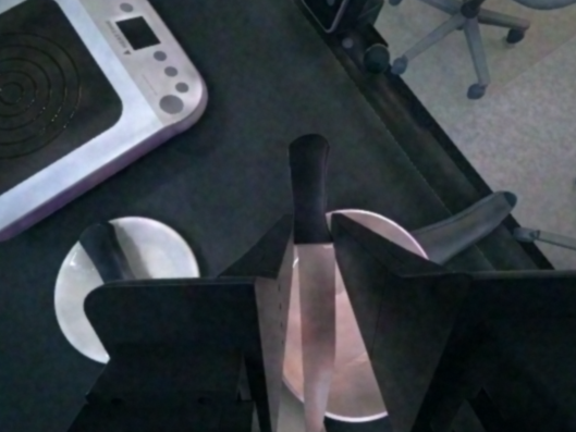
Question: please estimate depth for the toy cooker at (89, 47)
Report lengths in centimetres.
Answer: Its depth is about 14.9 cm.

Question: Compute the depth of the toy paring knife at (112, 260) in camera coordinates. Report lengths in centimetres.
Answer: Maybe 15.4 cm.

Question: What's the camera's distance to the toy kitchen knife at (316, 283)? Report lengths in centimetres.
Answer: It's roughly 10.3 cm from the lens.

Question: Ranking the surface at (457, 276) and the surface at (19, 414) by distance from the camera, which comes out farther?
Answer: The surface at (19, 414), I'd say.

